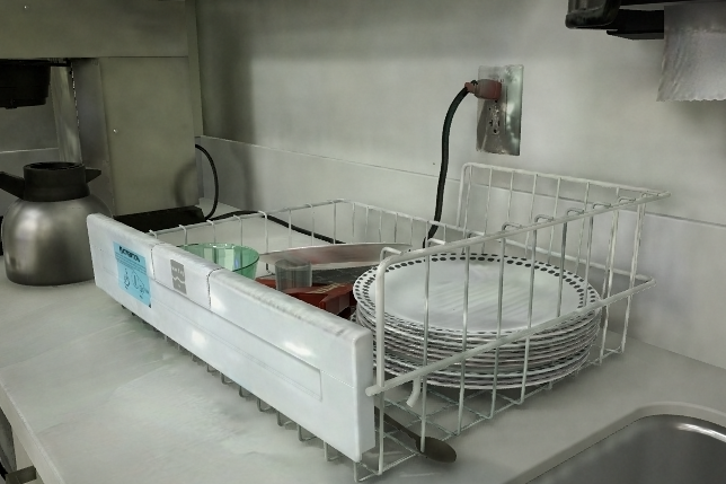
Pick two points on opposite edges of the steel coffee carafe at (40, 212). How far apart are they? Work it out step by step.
Real span ≈ 20.1 cm
Edge pixels: (30, 286), (47, 162)
Apparent span = √((47 − 30)² + (286 − 162)²) = 125 px
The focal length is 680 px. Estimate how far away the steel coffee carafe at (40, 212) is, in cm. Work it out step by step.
Distance = focal length × real span ÷ apparent span = 680 × 20.1 ÷ 125 = 109.3 cm
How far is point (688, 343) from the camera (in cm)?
75.2
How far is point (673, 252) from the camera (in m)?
0.749
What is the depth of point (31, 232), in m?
0.995
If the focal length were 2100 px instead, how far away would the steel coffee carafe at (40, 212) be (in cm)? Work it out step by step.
Distance = focal length × real span ÷ apparent span = 2100 × 20.1 ÷ 125 = 337.7 cm
